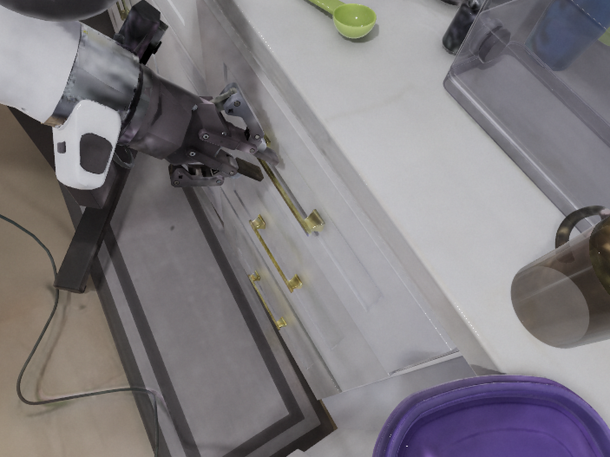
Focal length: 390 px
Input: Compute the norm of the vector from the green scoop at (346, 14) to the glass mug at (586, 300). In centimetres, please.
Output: Somewhere around 33.6 cm.
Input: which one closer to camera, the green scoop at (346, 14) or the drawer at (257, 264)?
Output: That would be the green scoop.
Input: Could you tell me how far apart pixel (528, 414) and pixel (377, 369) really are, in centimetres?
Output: Around 28.4 cm, point to point.
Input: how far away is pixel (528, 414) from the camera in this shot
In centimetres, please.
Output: Roughly 25.7 cm from the viewpoint.
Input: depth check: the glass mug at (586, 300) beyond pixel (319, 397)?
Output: no
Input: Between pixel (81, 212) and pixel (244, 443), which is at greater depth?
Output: Farther: pixel (81, 212)
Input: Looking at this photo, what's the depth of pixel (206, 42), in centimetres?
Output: 55.1 cm or so.
